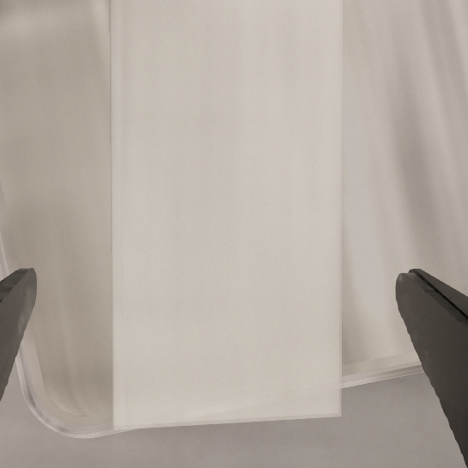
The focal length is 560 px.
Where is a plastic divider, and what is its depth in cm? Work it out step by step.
Location: (240, 197)
Edges: (110, 174), (341, 174)
Apparent size = 341 - 110 = 231 px
Physical size ≈ 5.3 cm
Distance = focal length × physical size / apparent size = 560 × 5.3 / 231 = 12.8 cm
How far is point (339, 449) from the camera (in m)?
0.229
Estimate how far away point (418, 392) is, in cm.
22.8
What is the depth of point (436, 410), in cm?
22.9
